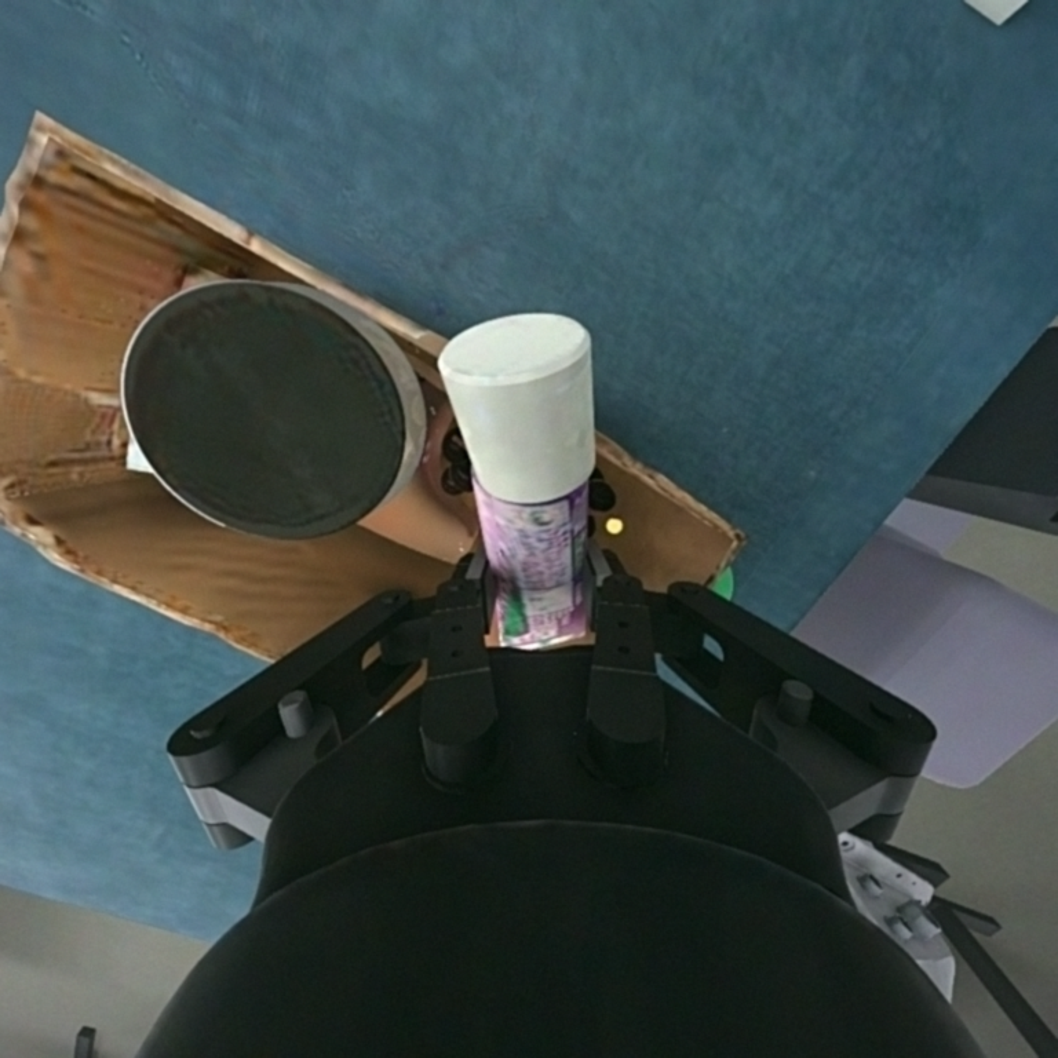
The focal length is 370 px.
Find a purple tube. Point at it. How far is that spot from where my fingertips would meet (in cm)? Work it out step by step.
Where the fingertips would meet: at (538, 567), depth ≈ 15.4 cm
Purple tube: at (546, 543), depth ≈ 11.1 cm
Forward = object depth - fingertip depth = 11.1 - 15.4 = -4.3 cm
Right of the fingertips ≈ 0.1 cm
Down from the fingertips ≈ -1.1 cm
Straight-line distance = √(forward² + right² + down²) = √((-4.3)² + 0.1² + (-1.1)²) = 4.4 cm
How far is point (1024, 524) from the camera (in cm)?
37.4
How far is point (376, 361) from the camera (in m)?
0.100
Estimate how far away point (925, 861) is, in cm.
39.1
